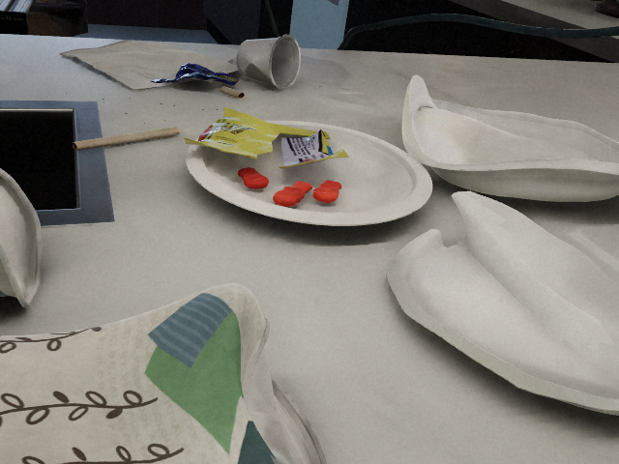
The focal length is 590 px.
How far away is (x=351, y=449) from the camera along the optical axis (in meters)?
0.201

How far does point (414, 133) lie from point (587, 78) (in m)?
0.462

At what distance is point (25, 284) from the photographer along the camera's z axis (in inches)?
9.82

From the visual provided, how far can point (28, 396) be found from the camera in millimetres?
152

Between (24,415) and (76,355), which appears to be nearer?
(24,415)

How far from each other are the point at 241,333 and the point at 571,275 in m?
0.180

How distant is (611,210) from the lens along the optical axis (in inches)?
15.96

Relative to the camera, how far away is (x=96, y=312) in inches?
9.63

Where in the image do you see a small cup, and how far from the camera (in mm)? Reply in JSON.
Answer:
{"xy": [251, 56], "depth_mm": 537}

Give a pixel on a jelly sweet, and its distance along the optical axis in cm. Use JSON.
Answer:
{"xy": [332, 187], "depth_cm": 35.9}

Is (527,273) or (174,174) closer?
(527,273)

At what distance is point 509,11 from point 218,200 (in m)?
1.236

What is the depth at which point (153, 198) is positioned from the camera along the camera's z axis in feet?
1.100

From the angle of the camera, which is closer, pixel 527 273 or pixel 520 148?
pixel 527 273

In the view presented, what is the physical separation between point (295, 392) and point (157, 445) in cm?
7.8

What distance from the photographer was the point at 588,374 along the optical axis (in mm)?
247

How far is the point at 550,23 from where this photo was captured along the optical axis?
1242mm

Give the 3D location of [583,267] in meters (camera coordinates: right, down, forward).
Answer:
(0.129, 0.017, 0.278)

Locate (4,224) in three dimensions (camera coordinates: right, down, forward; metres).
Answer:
(-0.123, -0.003, 0.239)

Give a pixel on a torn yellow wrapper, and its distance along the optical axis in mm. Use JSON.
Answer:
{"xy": [302, 152], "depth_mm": 394}
